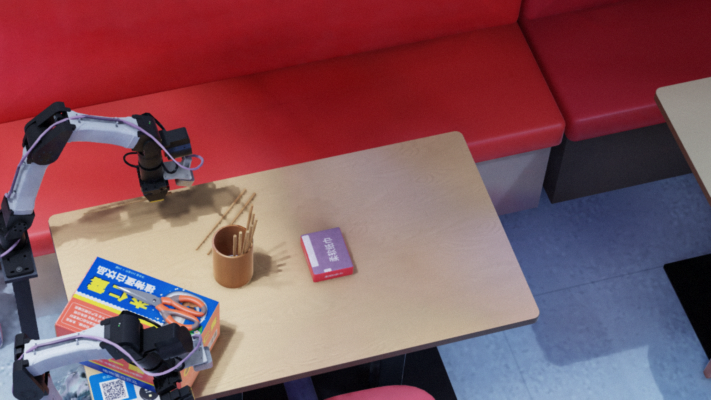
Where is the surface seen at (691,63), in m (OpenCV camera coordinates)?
(0.999, -0.406, 5.192)

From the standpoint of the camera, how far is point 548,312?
5.158 meters

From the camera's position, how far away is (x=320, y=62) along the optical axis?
16.797 ft

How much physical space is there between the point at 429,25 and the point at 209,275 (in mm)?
1243

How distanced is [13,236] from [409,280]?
3.183ft

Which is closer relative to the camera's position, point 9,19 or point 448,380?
point 9,19

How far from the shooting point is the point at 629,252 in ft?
17.405

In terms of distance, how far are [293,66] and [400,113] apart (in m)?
0.353

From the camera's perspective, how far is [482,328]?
4.233 meters

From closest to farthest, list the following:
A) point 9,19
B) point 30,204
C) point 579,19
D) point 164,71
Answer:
point 30,204 → point 9,19 → point 164,71 → point 579,19

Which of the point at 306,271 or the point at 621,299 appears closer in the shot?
the point at 306,271

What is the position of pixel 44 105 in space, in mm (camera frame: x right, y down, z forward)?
(-875, -267, 4913)

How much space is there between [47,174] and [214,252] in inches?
33.12

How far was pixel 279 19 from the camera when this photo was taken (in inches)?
193.61

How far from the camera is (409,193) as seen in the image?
14.665ft

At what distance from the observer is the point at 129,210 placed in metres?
4.393

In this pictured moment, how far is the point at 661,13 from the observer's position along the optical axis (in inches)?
208.92

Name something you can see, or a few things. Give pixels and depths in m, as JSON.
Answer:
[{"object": "orange-handled scissors", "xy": [144, 296], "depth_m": 4.063}]
